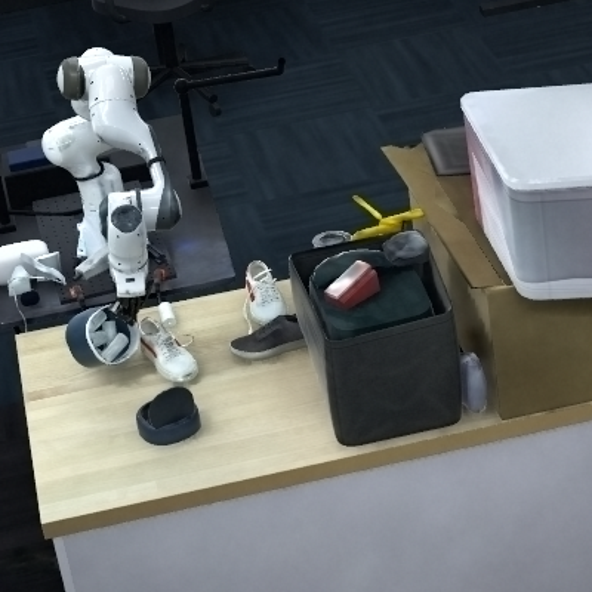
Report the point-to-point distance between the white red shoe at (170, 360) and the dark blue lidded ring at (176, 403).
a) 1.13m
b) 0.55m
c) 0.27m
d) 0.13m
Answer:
c)
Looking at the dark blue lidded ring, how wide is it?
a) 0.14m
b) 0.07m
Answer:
a)
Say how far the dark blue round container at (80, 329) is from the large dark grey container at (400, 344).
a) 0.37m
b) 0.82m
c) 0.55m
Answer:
b)
